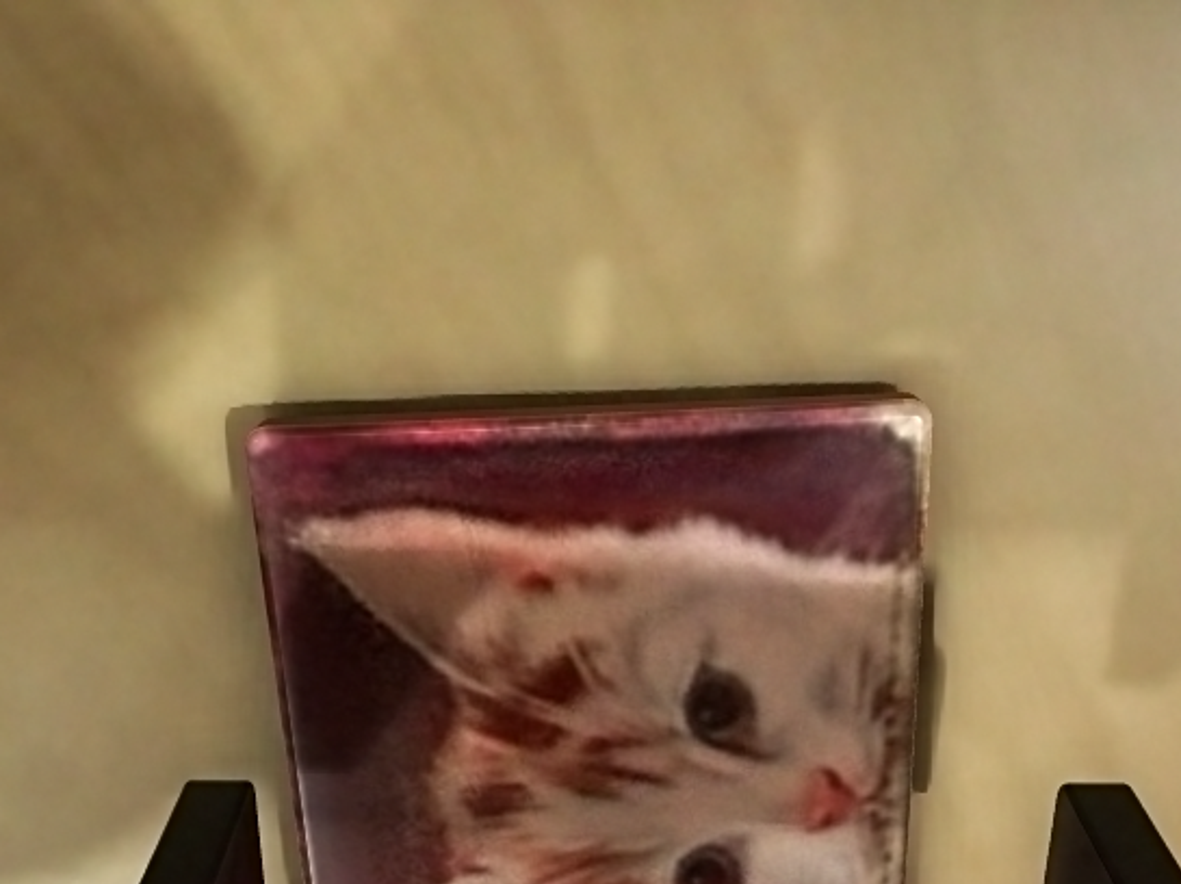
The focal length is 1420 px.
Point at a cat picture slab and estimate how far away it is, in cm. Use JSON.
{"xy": [701, 724], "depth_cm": 16.8}
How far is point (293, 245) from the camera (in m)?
0.154
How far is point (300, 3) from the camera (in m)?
0.145
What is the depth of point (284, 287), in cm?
15.6
